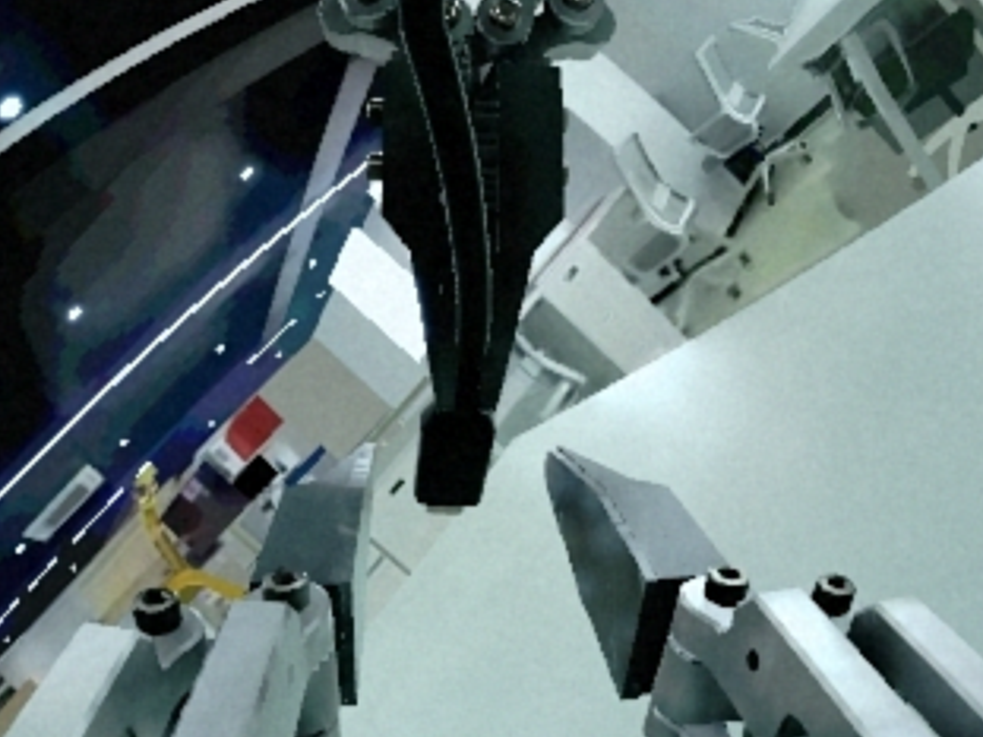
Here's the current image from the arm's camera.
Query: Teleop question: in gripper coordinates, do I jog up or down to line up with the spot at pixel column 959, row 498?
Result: The gripper should go down.
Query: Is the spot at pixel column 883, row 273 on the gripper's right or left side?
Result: Right, that's it.
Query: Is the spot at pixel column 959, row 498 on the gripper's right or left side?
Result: Right, that's it.
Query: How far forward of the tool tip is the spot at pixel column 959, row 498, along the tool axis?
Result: Looks like 3.3 centimetres.
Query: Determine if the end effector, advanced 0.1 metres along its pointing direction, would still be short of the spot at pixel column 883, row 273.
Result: Yep.
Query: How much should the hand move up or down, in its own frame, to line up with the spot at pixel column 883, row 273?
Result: You'd move 2.0 centimetres up.
